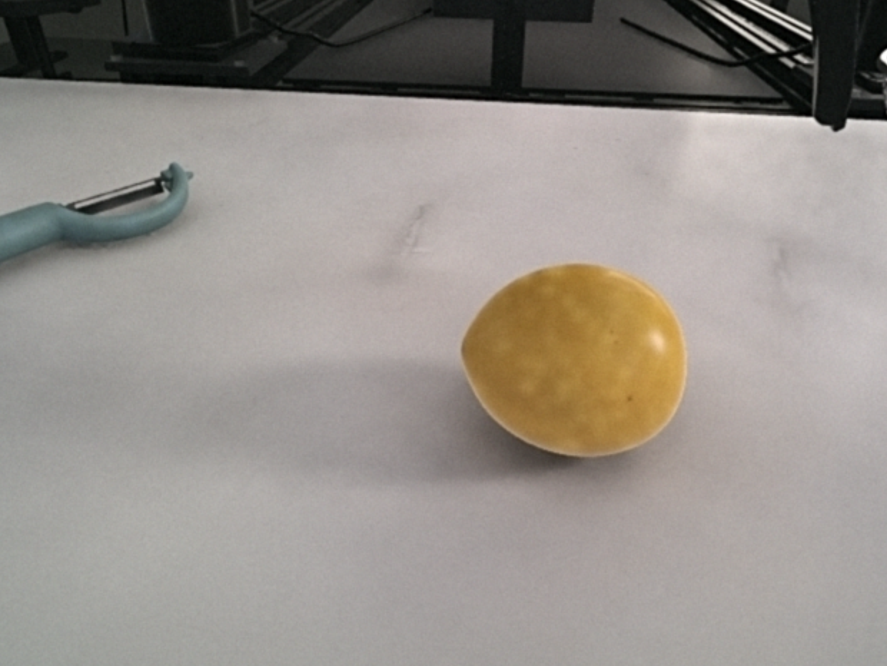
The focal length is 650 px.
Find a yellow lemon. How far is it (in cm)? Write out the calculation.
Pixel: (597, 377)
Edges: (462, 360), (686, 360)
Size in the image = 686 - 462 = 224 px
Actual size ≈ 6.3 cm
Distance from the camera = focal length × actual size / size in the image = 650 × 6.3 / 224 = 18.3 cm
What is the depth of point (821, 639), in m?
0.156
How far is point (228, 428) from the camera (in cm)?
21.0
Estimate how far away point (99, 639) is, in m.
0.152
